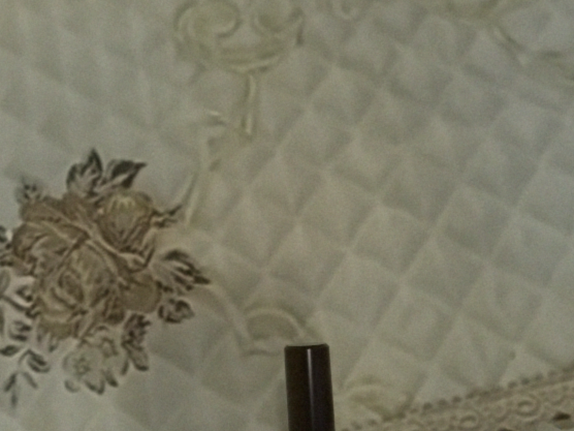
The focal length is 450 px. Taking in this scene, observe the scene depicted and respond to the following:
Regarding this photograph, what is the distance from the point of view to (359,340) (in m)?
0.21

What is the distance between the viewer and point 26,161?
0.24 meters

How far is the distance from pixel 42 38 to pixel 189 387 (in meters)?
0.22

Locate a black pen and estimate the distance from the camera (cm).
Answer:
[318,412], 13.3 cm

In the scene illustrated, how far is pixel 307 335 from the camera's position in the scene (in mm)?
211

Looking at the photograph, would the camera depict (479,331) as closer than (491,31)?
Yes

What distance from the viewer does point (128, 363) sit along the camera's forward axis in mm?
211

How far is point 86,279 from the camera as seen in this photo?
0.22 metres

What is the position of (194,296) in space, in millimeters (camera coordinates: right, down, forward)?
(-46, 40, 219)

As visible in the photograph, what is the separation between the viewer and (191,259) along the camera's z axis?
0.734 ft

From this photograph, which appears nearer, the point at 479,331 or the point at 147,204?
the point at 479,331

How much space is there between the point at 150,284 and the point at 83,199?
0.06 metres

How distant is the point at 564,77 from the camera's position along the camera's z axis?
24.3cm

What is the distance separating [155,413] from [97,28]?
0.22 meters

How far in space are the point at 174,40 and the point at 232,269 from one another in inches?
5.44

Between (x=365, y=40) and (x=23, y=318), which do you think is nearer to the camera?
(x=23, y=318)

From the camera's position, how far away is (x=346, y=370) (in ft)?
0.68

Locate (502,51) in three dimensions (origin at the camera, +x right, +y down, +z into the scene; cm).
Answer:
(11.9, -9.1, 24.8)
